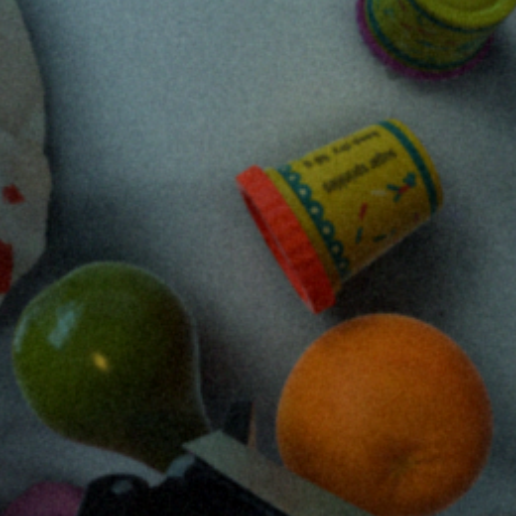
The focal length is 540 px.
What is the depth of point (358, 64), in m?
0.187
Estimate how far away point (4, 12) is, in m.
0.163
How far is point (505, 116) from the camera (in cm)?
19.2
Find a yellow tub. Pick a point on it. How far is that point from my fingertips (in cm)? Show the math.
Where the fingertips would meet: pixel (391, 406), depth ≈ 17.3 cm
Yellow tub: pixel (387, 183), depth ≈ 16.0 cm
Forward = object depth - fingertip depth = 16.0 - 17.3 = -1.3 cm
Right of the fingertips ≈ -0.3 cm
Down from the fingertips ≈ -6.9 cm
Total distance = √(forward² + right² + down²) = √((-1.3)² + (-0.3)² + (-6.9)²) = 7.0 cm
